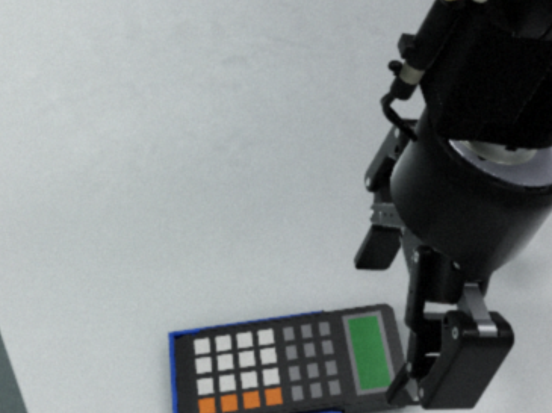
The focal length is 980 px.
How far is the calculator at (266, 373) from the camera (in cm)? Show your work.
True span ≈ 13.6 cm
Edge pixels: (177, 386), (403, 354)
Span in the image = √((403 - 177)² + (386 - 354)²) = 228 px
Distance = focal length × true span / span in the image = 980 × 13.6 / 228 = 58.5 cm
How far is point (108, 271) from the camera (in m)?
0.654
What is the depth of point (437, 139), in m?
0.423
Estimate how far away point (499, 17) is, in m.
0.356
